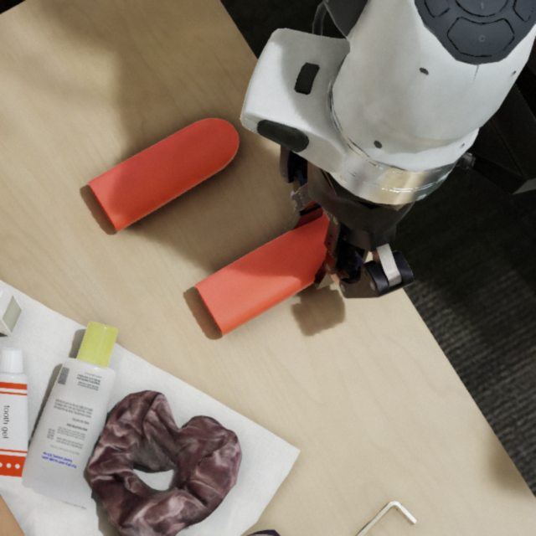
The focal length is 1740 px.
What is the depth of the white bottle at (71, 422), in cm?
118.5
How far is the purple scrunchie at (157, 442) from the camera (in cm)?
116.8
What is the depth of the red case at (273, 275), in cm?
118.0
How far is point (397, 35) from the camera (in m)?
0.891
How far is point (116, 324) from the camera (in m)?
1.205
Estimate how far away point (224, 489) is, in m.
1.150
